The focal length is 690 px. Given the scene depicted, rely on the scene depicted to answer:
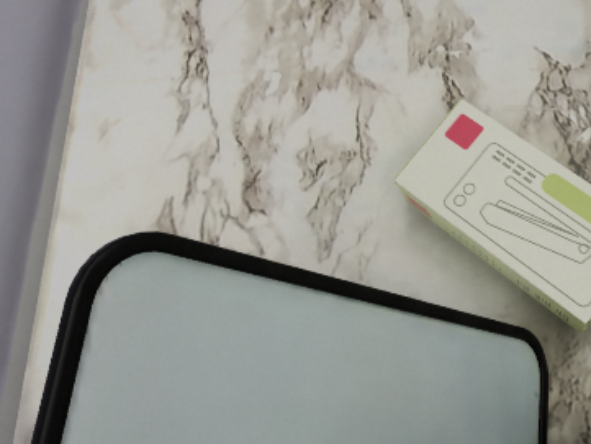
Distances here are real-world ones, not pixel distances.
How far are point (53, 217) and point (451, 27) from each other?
0.257 meters

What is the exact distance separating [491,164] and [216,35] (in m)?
0.201

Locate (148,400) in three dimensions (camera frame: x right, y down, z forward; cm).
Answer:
(-3.6, 4.4, 18.3)

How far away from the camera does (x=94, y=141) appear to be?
1.437 ft

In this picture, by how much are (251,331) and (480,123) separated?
17.6 cm

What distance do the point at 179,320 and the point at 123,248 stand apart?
0.025m

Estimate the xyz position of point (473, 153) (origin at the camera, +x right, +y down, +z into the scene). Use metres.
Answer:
(0.085, -0.033, 0.321)

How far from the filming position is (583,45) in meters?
0.353

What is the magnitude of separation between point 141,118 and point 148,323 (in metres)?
0.268

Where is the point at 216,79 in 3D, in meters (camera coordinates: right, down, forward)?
(-0.046, -0.086, 0.423)

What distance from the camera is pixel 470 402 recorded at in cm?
26.3

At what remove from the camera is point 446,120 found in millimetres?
330

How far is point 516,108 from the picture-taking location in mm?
356

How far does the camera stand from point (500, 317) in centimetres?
33.1

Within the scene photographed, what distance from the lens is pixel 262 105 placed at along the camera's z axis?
40.7 cm

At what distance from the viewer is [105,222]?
0.419m

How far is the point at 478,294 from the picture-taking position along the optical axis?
0.337 m
